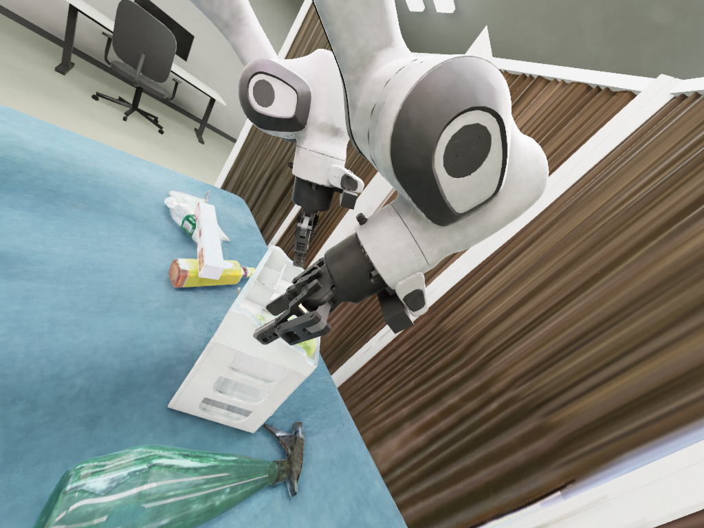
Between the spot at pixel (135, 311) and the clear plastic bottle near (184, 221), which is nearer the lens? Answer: the spot at pixel (135, 311)
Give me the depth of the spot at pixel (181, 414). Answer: 363 millimeters
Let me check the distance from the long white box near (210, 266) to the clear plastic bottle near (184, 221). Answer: 280 millimeters
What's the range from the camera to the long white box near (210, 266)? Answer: 516 millimeters
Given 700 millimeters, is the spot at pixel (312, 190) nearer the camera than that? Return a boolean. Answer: true
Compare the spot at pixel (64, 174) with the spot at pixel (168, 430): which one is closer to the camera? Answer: the spot at pixel (168, 430)
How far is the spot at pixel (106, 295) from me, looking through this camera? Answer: 428 millimeters
